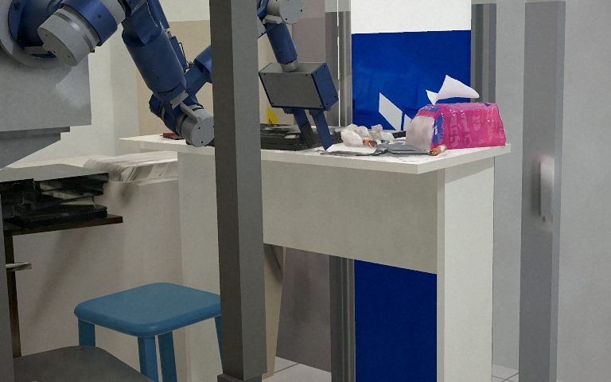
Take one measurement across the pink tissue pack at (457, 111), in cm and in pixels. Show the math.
Physical span ≈ 17.1 cm
Edge pixels: (417, 114), (498, 109)
Apparent span = sqrt((498 - 417)^2 + (114 - 109)^2) = 81 px
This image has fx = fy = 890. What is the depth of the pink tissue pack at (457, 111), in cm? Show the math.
Distance from the camera = focal length * physical span / apparent span = 890 * 17.1 / 81 = 187.9 cm
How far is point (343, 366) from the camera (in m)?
2.381
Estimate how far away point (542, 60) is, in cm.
194.4
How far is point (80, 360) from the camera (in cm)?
191.5
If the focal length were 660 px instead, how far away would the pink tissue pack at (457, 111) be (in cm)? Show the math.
Distance from the camera = focal length * physical span / apparent span = 660 * 17.1 / 81 = 139.3 cm
